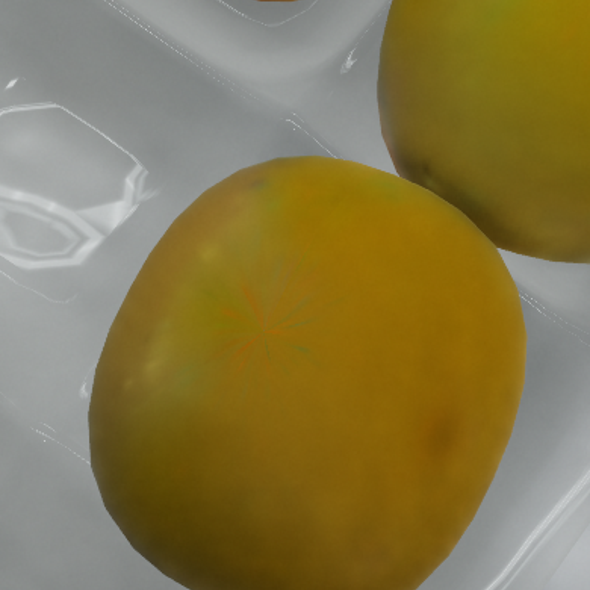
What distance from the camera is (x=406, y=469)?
4.58 inches

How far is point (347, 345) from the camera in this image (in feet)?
0.376

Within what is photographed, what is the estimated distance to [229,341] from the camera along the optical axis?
117 mm

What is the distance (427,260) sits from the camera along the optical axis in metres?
0.120

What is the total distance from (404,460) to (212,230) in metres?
0.031

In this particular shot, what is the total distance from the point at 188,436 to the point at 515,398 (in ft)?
0.124

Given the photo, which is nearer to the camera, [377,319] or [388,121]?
[377,319]

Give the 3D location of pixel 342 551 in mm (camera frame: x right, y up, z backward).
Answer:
(5, -26, -117)

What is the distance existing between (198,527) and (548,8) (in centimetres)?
6.6

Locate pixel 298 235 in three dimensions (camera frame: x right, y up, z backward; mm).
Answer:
(0, 6, -119)

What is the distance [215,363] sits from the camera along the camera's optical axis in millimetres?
116

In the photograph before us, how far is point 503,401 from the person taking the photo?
0.126 m

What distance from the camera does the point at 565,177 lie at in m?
0.127

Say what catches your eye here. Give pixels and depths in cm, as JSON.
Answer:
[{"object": "persimmon", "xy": [235, 447], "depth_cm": 11.4}]

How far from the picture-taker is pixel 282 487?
114 mm

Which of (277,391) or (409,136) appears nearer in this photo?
(277,391)
